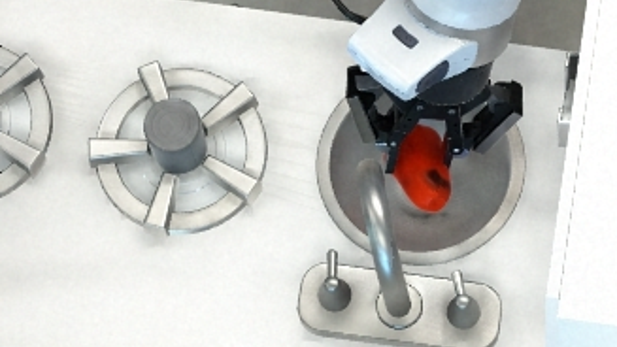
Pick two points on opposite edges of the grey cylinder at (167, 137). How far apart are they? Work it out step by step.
Physical span ≈ 4.2 cm
Opposite edges: (149, 144), (201, 127)
Apparent span = √((201 - 149)² + (144 - 127)²) = 55 px
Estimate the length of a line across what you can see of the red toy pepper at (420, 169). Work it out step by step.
Physical span ≈ 4.2 cm
Opposite edges: (392, 176), (443, 164)
Apparent span = √((443 - 392)² + (176 - 164)²) = 52 px
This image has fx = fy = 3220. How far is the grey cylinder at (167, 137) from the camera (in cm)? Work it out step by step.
Distance = focal length × physical span / apparent span = 3220 × 4.2 / 55 = 245.9 cm
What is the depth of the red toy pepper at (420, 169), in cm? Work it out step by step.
Distance = focal length × physical span / apparent span = 3220 × 4.2 / 52 = 260.1 cm
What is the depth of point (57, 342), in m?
2.49
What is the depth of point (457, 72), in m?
2.37
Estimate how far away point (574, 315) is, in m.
2.11
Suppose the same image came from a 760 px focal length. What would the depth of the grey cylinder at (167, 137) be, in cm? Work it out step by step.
Distance = focal length × physical span / apparent span = 760 × 4.2 / 55 = 58.0 cm
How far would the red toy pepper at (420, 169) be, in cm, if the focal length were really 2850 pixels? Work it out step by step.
Distance = focal length × physical span / apparent span = 2850 × 4.2 / 52 = 230.2 cm
